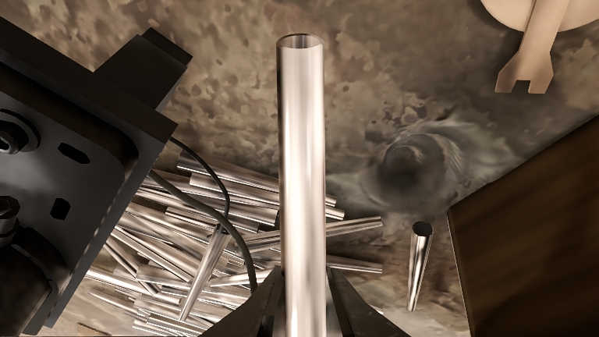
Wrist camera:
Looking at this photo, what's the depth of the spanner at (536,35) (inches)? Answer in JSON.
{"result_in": 9.5}
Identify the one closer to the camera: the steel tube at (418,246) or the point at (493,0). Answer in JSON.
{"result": "point at (493,0)"}
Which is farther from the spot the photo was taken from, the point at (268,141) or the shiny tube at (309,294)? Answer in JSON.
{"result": "point at (268,141)"}
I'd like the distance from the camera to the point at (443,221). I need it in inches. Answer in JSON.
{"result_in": 15.0}
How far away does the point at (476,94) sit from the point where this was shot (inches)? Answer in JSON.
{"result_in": 11.3}
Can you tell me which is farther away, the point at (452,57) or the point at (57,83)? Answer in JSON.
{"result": "point at (452,57)"}
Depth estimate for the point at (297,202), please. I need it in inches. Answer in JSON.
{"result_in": 4.0}
